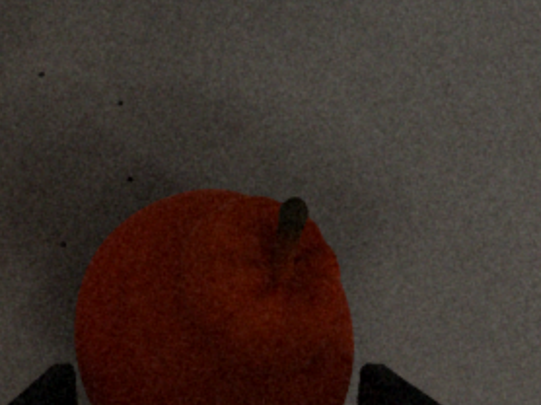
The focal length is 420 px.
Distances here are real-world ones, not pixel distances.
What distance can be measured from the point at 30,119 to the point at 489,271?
0.681 ft

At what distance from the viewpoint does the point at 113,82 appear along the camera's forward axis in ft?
0.619

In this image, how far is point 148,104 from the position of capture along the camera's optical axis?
18.9 cm

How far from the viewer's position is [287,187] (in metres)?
0.188

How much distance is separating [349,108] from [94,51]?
0.124 meters

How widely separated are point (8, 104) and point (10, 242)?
2.64 inches

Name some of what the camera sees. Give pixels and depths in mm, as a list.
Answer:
- orange [232, 347]: 83 mm

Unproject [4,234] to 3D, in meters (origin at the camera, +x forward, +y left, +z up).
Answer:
(0.158, 0.114, -0.014)

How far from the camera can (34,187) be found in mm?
167

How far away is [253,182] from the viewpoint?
0.186 m

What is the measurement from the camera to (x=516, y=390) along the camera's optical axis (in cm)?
18.0

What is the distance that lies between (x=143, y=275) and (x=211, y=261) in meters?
0.023

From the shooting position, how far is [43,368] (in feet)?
0.482

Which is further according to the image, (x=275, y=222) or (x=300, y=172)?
(x=300, y=172)

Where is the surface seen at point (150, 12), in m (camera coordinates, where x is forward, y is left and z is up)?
(0.204, 0.062, 0.095)

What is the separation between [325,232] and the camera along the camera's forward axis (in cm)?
18.5

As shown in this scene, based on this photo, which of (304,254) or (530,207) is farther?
(530,207)
